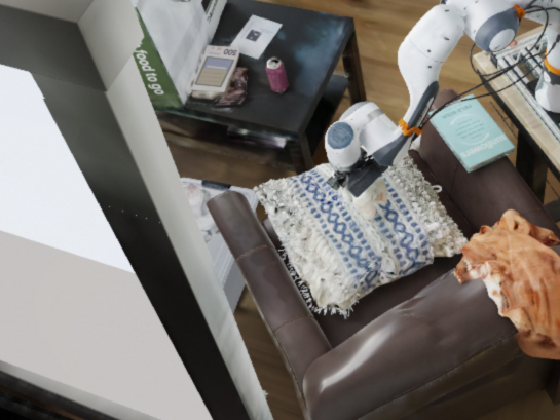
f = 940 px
distance camera the white paper card at (x=249, y=41)
a: 6 ft
b: 11 ft
b
Give me the range from the camera to the pink soda can at (x=278, y=78).
a: 28 ft
b: 17 ft
c: 11 ft
c
Estimate the real-world distance between the orange blanket at (x=521, y=293) and the white paper card at (x=249, y=41).
a: 3 ft
b: 5 ft
b
The spot at (x=408, y=376) from the white rectangular box at (x=217, y=77), distance?
a: 5 ft
b: 9 ft
a
Please tell me whether the orange blanket at (x=521, y=293) or the white rectangular box at (x=217, y=77) is farther from the camera.
a: the orange blanket
b: the white rectangular box
b
From the viewpoint of this shot, is the spot at (x=196, y=306) under 2 ft away?
a: No
b: Yes
a
